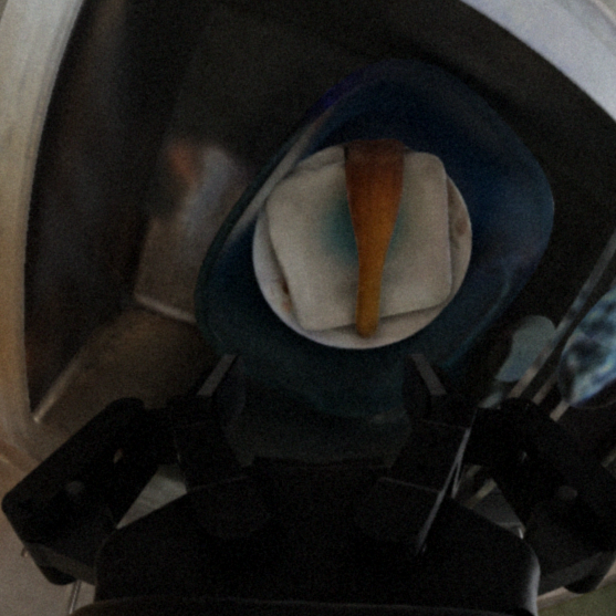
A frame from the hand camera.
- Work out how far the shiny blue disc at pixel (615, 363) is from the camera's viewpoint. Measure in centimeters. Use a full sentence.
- From the viewpoint of this photo, the shiny blue disc at pixel (615, 363) is 23.3 centimeters away.
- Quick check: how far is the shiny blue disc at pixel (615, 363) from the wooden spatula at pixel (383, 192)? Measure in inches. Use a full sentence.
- The distance from the shiny blue disc at pixel (615, 363) to the wooden spatula at pixel (383, 192) is 9.6 inches.
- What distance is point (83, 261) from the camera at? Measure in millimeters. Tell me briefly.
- The distance between the lens and point (83, 261) is 265 millimeters.
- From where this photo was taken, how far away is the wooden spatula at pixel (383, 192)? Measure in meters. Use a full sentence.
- The estimated depth of the wooden spatula at pixel (383, 192) from the camera is 0.300 meters.
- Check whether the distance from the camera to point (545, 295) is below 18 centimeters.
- no
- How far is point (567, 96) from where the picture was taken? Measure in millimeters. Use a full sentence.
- Seen from the camera, point (567, 96) lies at a depth of 155 millimeters.
